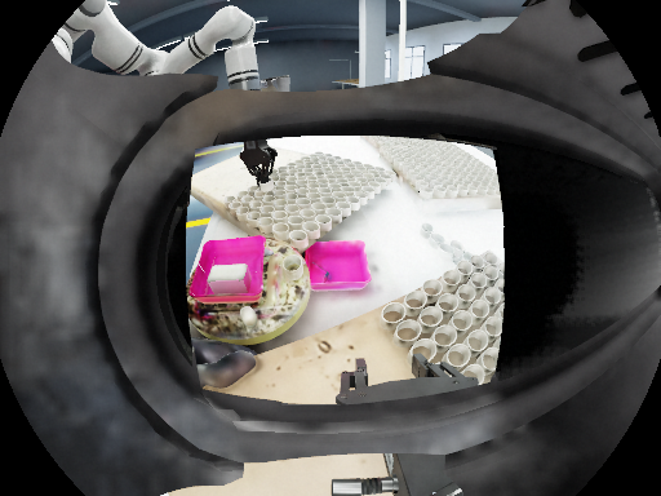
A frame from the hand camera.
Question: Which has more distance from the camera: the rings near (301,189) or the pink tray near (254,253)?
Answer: the rings

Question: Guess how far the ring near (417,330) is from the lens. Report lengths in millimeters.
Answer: around 270 mm

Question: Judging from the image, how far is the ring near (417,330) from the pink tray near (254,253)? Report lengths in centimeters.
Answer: around 25.8 cm

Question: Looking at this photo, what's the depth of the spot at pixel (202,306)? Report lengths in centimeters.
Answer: around 29.4 cm

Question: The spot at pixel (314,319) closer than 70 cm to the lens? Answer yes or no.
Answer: yes

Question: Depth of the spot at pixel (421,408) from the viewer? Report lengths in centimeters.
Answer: around 1.5 cm

